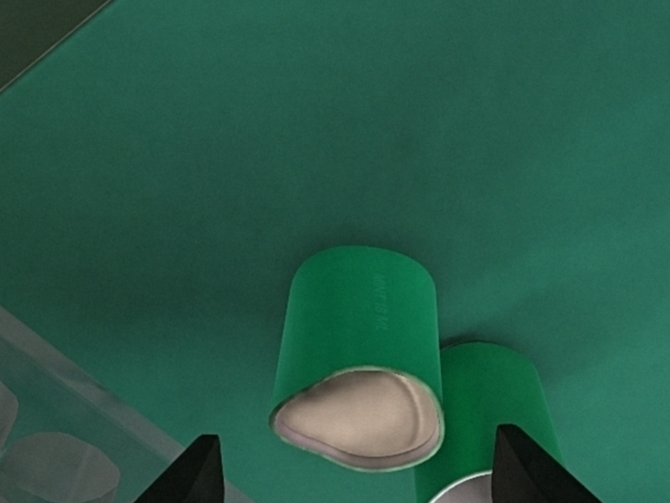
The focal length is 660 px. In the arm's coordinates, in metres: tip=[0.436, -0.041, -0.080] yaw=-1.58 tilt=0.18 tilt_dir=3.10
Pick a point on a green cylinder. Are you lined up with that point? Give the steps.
Green cylinder: pixel (361, 385)
Where the gripper would land: (356, 408)
Offset right in the picture ~ 0.001 m
Offset up in the picture ~ 0.006 m
Picture right, in the arm's axes = (cos(yaw), sin(yaw)) = (cos(-1.58), sin(-1.58)) = (-0.009, -1.000)
Picture up, in the arm's axes = (-sin(yaw), cos(yaw)) = (1.000, -0.009)
Move = offset right * picture right + offset up * picture up = 0.001 * (-0.009, -1.000) + 0.006 * (1.000, -0.009) = (0.006, -0.001) m
New position = tip + move = (0.436, -0.041) + (0.006, -0.001) = (0.442, -0.042) m
Length of the move = sqrt(0.006**2 + (-0.001)**2) = 0.006 m
Lined up (within 0.02 m)? 0.006 < 0.02, so yes
